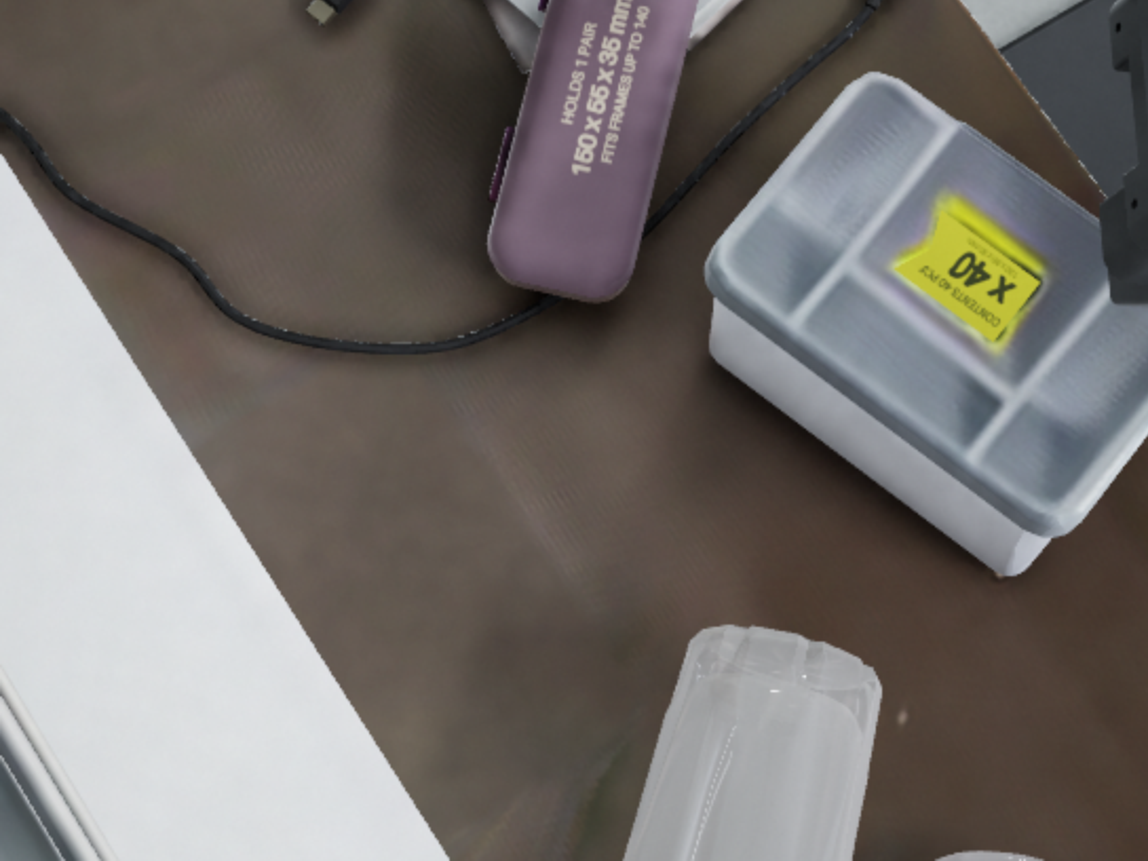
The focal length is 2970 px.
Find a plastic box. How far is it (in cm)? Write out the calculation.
Pixel: (957, 372)
Endpoints: (766, 183), (1128, 457)
Size in pixels = √((1128 - 766)² + (457 - 183)²) = 454 px
Physical size ≈ 13.9 cm
Depth = focal length × physical size / size in pixels = 2970 × 13.9 / 454 = 90.9 cm
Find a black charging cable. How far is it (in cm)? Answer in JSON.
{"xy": [553, 298], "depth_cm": 98.9}
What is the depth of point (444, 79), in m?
1.017
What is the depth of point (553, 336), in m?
0.990
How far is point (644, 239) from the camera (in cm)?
100.3
